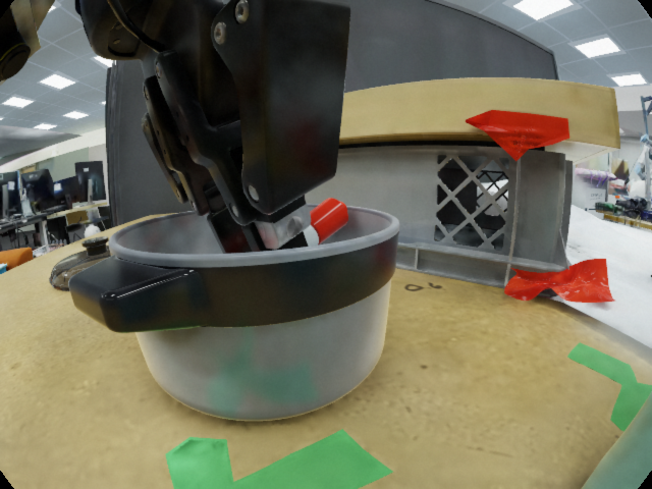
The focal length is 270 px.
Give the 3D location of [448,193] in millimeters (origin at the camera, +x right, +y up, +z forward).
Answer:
(101, 42, 206)

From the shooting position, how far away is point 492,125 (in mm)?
153

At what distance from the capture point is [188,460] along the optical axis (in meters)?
0.057

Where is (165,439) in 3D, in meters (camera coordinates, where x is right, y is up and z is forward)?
(-0.053, -0.064, 0.063)

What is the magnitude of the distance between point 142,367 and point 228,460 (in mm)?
67

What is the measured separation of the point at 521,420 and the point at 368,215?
118mm

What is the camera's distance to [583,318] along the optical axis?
11.9cm

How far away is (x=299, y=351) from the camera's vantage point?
0.232 feet

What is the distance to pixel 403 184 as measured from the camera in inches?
9.06

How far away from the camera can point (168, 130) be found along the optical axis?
92 millimetres

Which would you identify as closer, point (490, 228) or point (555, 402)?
point (555, 402)

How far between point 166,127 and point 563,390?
0.198m

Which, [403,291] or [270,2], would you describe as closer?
[270,2]

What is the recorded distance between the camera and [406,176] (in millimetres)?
227

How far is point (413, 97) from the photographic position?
185mm

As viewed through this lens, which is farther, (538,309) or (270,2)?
(538,309)

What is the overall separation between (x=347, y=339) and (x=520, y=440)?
0.071 metres
